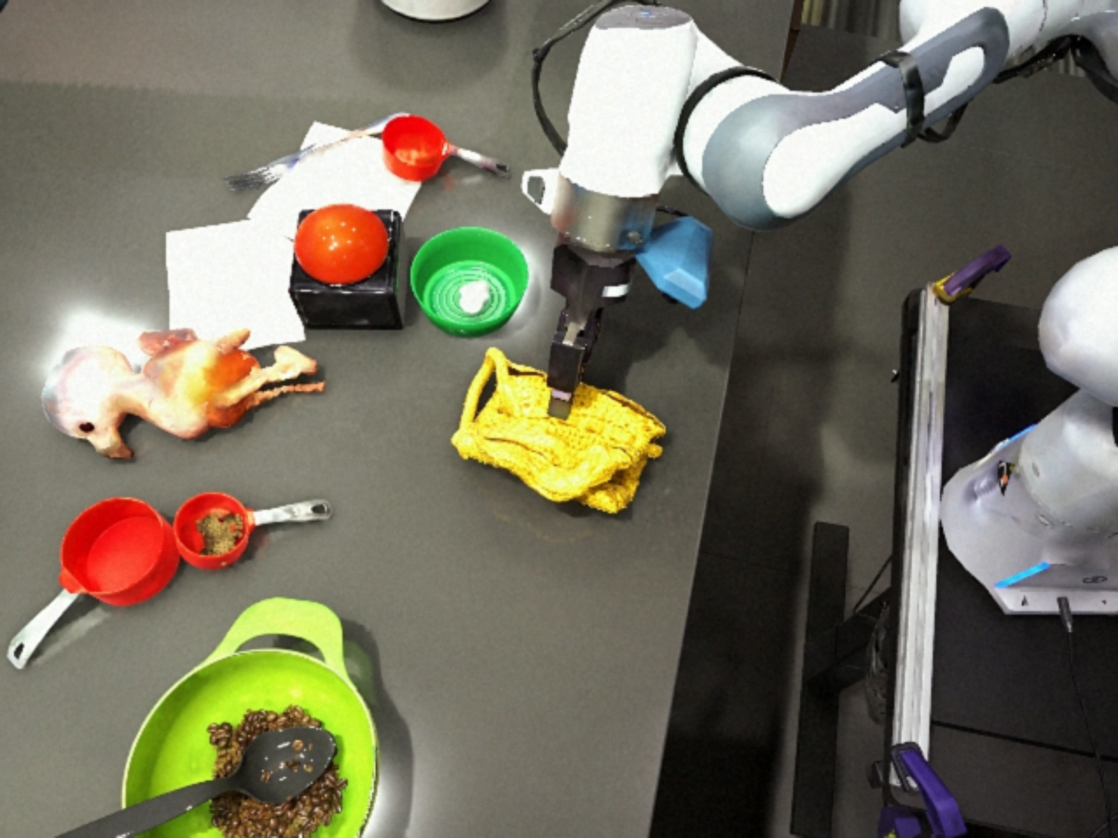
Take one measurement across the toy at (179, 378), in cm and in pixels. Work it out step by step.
Real size ≈ 10.8 cm
Edges: (169, 330), (193, 439)
Size in the image = sqrt((193 - 169)^2 + (439 - 330)^2) = 112 px
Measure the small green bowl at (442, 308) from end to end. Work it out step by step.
Real size ≈ 12.1 cm
Edges: (429, 320), (509, 240)
Size in the image = sqrt((509 - 429)^2 + (320 - 240)^2) = 113 px
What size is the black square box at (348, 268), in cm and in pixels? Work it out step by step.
Real size ≈ 13.0 cm
Edges: (348, 202), (348, 329)
Size in the image = 329 - 202 = 127 px
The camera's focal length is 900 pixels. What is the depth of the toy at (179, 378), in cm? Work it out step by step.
Depth = focal length * real size / size in the image = 900 * 10.8 / 112 = 86.8 cm
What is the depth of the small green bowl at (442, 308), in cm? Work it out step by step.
Depth = focal length * real size / size in the image = 900 * 12.1 / 113 = 96.4 cm
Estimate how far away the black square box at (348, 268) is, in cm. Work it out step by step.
Depth = focal length * real size / size in the image = 900 * 13.0 / 127 = 92.1 cm
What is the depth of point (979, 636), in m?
0.893
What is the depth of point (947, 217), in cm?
218.6
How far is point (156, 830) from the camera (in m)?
0.686
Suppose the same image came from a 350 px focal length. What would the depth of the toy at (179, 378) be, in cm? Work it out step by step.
Depth = focal length * real size / size in the image = 350 * 10.8 / 112 = 33.8 cm
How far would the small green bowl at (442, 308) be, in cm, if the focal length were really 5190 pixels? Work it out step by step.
Depth = focal length * real size / size in the image = 5190 * 12.1 / 113 = 555.7 cm
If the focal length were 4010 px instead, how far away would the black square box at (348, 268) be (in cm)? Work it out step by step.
Depth = focal length * real size / size in the image = 4010 * 13.0 / 127 = 410.5 cm
